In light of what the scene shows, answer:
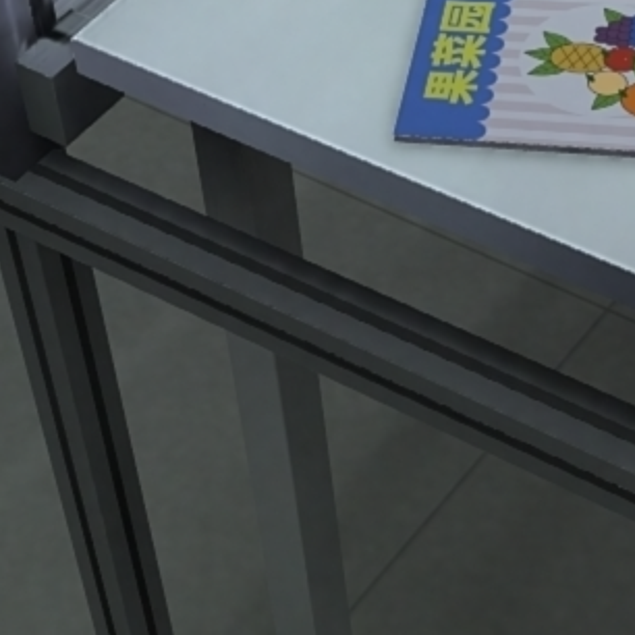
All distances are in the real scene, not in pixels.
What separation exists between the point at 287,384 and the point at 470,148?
32.7 cm

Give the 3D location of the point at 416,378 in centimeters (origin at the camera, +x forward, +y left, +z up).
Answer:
(122.1, -5.2, -3.2)

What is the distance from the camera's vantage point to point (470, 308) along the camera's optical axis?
6.974 ft

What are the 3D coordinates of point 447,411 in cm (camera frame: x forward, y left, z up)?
(122.3, -6.9, -5.0)

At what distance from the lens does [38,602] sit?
1.93 metres

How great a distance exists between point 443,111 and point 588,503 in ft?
2.70

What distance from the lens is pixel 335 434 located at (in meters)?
2.03

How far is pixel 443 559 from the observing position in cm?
192.8

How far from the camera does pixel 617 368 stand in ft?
6.75

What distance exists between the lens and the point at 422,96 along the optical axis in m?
1.20

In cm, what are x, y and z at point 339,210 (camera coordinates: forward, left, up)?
(223.1, -2.1, 10.4)

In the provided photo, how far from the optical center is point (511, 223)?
1.14 m

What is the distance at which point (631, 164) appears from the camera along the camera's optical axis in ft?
3.81

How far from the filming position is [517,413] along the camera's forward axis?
1191 millimetres
